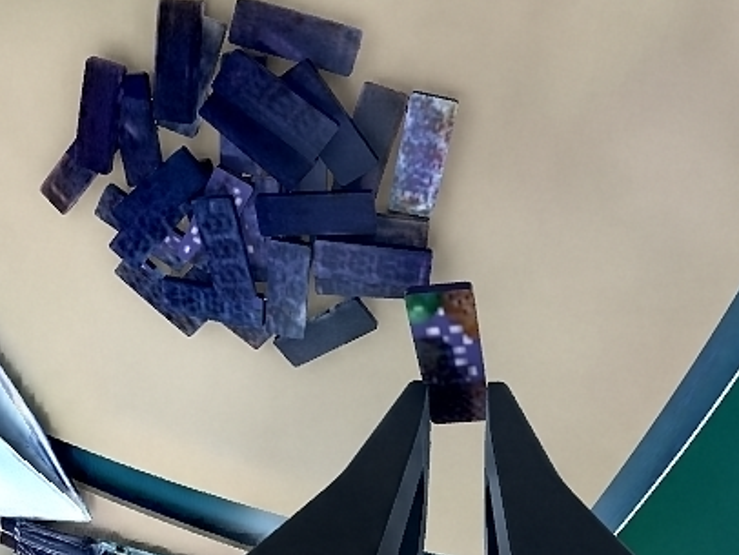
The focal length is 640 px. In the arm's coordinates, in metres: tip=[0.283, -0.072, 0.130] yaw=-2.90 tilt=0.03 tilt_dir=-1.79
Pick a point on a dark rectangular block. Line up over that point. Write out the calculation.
Dark rectangular block: pixel (286, 33)
Where the gripper would land: (461, 262)
Error right in the picture ≈ -0.036 m
Error up in the picture ≈ 0.055 m
Picture right, in the arm's axes = (cos(yaw), sin(yaw)) = (cos(-2.90), sin(-2.90)) = (-0.971, -0.239)
Picture up, in the arm's axes = (-sin(yaw), cos(yaw)) = (0.239, -0.971)
Move = error right × picture right + error up × picture up = -0.036 × (-0.971, -0.239) + 0.055 × (0.239, -0.971) = (0.048, -0.045) m
Goal = tip + move = (0.283, -0.072) + (0.048, -0.045) = (0.331, -0.117) m
Distance to move = √(0.048² + (-0.045)²) = 0.066 m
Lined up before moving (within 0.02 m)? 0.066 ≥ 0.02, so no
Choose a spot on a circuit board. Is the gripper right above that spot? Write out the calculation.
Circuit board: pixel (53, 541)
Where the gripper would land: (461, 262)
Error right in the picture ≈ -0.167 m
Error up in the picture ≈ -0.129 m
Picture right, in the arm's axes = (cos(yaw), sin(yaw)) = (cos(-2.90), sin(-2.90)) = (-0.971, -0.239)
Picture up, in the arm's axes = (-sin(yaw), cos(yaw)) = (0.239, -0.971)
Move = error right × picture right + error up × picture up = -0.167 × (-0.971, -0.239) + (-0.129) × (0.239, -0.971) = (0.131, 0.165) m
Goal = tip + move = (0.283, -0.072) + (0.131, 0.165) = (0.414, 0.093) m
Distance to move = √(0.131² + 0.165²) = 0.211 m
Lined up (within 0.02 m)? 0.211 ≥ 0.02, so no
